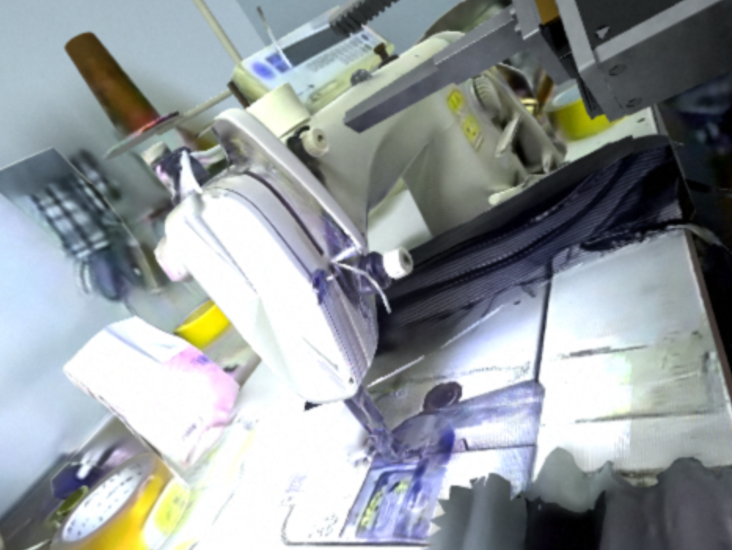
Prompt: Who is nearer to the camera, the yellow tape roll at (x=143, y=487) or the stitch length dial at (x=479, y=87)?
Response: The yellow tape roll.

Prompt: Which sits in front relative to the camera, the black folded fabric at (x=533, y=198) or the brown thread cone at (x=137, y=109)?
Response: The black folded fabric.

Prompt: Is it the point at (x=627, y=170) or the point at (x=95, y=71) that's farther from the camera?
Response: The point at (x=95, y=71).

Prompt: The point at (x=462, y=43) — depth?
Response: 21.4cm.

